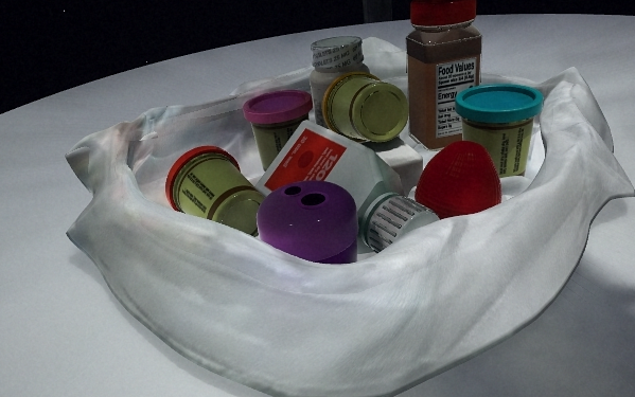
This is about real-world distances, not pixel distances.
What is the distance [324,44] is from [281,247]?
0.204 m

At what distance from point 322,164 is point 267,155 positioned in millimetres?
92

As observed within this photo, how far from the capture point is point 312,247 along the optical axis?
0.201 meters

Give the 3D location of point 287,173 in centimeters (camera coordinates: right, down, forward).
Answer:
(-1.7, -1.5, 28.9)

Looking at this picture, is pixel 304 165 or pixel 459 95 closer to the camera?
pixel 304 165

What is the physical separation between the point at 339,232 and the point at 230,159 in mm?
134

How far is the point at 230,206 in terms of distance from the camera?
272 mm

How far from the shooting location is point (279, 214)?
0.676 ft

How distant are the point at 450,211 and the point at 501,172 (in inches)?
2.82

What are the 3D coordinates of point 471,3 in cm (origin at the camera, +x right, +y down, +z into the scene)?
(10.2, -13.0, 32.7)

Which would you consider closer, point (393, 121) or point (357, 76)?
point (393, 121)

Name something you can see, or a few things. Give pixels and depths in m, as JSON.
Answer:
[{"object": "yellow tub", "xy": [376, 107], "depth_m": 0.308}, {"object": "white plastic bag", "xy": [481, 276], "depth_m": 0.208}]

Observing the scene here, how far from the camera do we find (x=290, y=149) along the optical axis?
0.298 meters

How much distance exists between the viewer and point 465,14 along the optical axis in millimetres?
327

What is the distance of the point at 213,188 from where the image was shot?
279mm

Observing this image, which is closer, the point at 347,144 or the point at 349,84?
the point at 347,144

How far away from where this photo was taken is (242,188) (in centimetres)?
27.8

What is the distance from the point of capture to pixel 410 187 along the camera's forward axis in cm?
31.1
